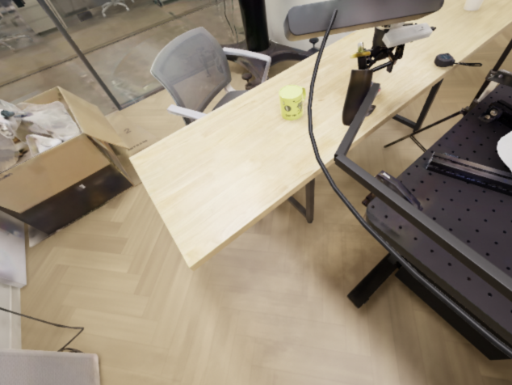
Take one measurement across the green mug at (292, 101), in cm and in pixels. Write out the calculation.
Actual size: about 12.3 cm
Endpoints: (292, 84), (292, 120)
Size in the image = 120 - 84 = 36 px
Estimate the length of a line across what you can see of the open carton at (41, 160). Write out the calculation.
Actual size: about 93.9 cm
Endpoints: (33, 97), (52, 232)
Size in the image = sqrt((52 - 33)^2 + (232 - 97)^2) = 136 px
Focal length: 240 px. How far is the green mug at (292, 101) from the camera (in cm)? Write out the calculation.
Depth = focal length * actual size / size in the image = 240 * 12.3 / 36 = 82.0 cm
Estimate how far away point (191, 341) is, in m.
1.087
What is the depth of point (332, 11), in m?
0.263
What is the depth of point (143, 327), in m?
1.150
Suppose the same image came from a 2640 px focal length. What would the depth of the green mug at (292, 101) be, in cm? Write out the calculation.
Depth = focal length * actual size / size in the image = 2640 * 12.3 / 36 = 902.0 cm
